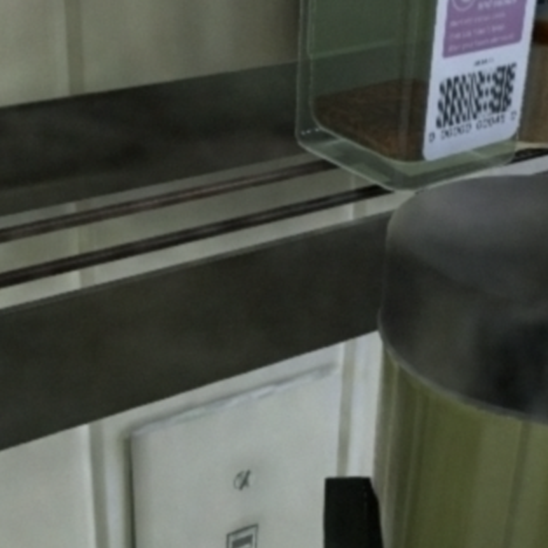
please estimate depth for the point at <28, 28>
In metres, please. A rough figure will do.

0.26

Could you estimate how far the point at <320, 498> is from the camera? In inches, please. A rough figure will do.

15

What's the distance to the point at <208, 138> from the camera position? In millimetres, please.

295

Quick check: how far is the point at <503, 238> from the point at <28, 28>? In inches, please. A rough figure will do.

6

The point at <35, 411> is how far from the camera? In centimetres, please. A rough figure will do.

19

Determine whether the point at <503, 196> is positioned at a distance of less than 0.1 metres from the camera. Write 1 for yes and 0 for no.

0

